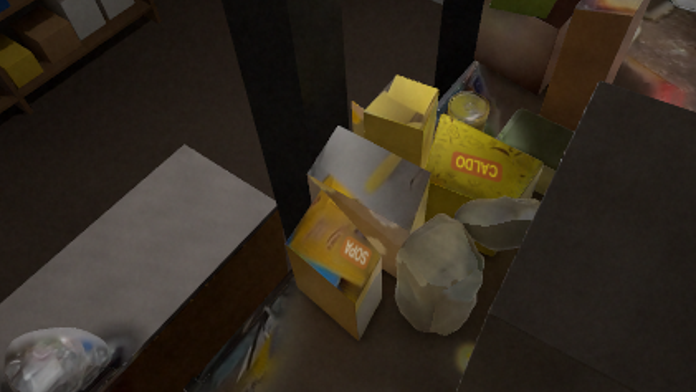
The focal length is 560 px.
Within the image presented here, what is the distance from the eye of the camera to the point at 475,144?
818 mm

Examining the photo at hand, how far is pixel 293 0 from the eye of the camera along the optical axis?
2.777 feet

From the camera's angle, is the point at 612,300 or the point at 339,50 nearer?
the point at 612,300

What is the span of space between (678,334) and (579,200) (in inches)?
4.85

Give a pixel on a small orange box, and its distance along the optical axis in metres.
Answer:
[346, 282], 0.696 metres

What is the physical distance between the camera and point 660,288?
15.89 inches

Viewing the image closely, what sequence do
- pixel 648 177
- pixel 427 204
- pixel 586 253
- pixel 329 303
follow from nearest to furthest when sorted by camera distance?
pixel 586 253
pixel 648 177
pixel 329 303
pixel 427 204

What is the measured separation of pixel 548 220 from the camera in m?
0.442

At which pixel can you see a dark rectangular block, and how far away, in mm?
(622, 298), 401 mm

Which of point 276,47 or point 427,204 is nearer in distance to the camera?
point 427,204

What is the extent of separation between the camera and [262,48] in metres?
0.954

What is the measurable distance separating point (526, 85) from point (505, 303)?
2.425 ft

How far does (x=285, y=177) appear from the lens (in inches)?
49.92

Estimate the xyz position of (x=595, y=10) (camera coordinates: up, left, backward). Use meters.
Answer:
(0.265, -0.355, -0.788)

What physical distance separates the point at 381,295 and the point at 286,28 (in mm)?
437

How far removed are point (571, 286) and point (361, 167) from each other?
0.421m

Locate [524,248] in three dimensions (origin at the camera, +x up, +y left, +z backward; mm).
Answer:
(-41, -138, -428)

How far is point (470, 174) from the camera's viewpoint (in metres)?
0.786

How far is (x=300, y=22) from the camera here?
0.887 metres
